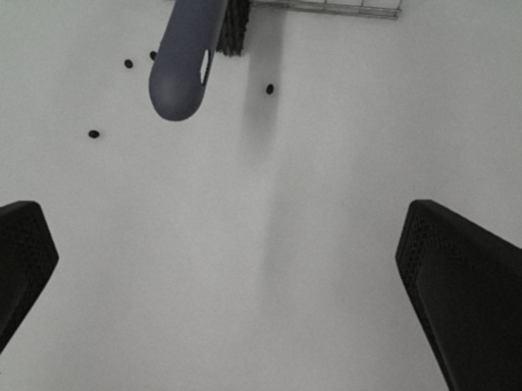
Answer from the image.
which direction should the robot hand go, and how much, to face the silver wire rack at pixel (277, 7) straight on
Answer:
28 millimeters to the right, 51 millimeters up.
Figure out whether the grey purple brush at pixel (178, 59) lies left or right of the hand.
Answer:
Left.
Does the hand's line of travel pass pixel (155, 148) at a distance of 50 millimeters or less?
Answer:
No.
Compute the distance along the gripper's forward axis from the finger tips to the grey purple brush.
Answer:
113 millimeters.
From the gripper's perspective, how far above or below its aim is the grey purple brush?
Answer:
29 millimeters up.
Give the lateral move that would center the gripper on pixel (359, 106).
Answer:
108 millimeters to the right.
Where does pixel (496, 67) sit laterally compared with the fingertips?
Answer:
249 millimeters to the right.
Along the approach axis only, how far from the fingertips to the silver wire rack?
Answer:
322 millimeters.
